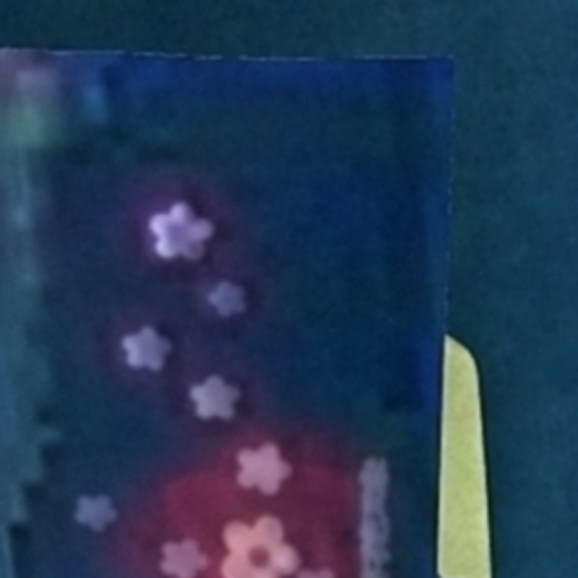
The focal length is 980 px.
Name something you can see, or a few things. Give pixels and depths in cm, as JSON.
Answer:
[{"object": "dark blue box", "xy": [293, 564], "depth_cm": 11.9}]

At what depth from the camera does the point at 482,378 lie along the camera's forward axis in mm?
217

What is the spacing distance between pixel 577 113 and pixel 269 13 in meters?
0.07

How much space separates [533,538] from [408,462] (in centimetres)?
11.5

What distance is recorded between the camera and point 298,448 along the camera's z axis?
11.7cm

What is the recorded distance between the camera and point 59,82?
0.11m

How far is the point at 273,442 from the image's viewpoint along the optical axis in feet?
0.38

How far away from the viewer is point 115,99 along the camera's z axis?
11.2cm

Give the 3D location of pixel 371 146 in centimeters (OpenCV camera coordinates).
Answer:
(1.0, -1.7, 11.5)

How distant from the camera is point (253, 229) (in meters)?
0.12

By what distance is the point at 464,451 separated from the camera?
18.9 centimetres

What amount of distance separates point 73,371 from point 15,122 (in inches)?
1.19

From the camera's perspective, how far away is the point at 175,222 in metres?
0.11

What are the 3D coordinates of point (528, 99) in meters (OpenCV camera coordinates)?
(0.051, -0.041, 0.210)

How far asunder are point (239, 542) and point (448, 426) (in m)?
0.08
